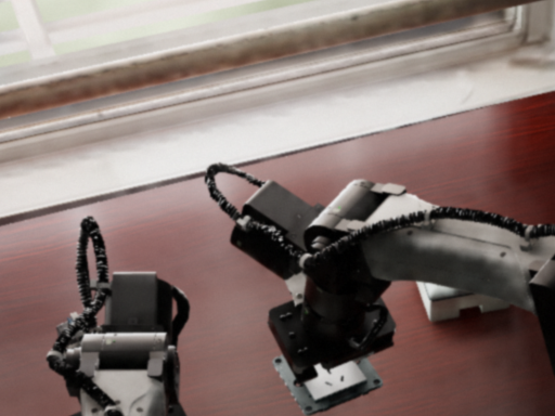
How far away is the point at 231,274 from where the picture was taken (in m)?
2.204

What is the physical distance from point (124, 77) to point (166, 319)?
1.761 ft

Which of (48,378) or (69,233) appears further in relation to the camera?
(69,233)

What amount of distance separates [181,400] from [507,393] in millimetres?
329

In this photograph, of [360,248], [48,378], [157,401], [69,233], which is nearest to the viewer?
[157,401]

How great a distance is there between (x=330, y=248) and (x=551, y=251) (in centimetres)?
19.5

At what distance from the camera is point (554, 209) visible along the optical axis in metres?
2.254

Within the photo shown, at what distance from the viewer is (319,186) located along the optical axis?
90.19 inches

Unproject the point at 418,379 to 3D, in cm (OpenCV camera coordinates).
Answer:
(14.3, 17.4, 209.5)

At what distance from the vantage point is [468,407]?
2.067 metres

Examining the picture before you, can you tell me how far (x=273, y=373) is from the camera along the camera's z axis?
210.8 cm

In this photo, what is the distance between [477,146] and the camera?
7.632 feet

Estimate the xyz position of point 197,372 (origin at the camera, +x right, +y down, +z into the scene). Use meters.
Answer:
(-0.081, 0.168, 2.112)

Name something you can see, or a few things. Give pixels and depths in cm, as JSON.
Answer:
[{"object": "window guard rail", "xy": [334, 33], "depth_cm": 224.6}]

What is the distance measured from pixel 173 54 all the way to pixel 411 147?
0.988 ft

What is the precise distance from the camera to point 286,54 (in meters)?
2.244

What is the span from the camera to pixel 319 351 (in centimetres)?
186.3
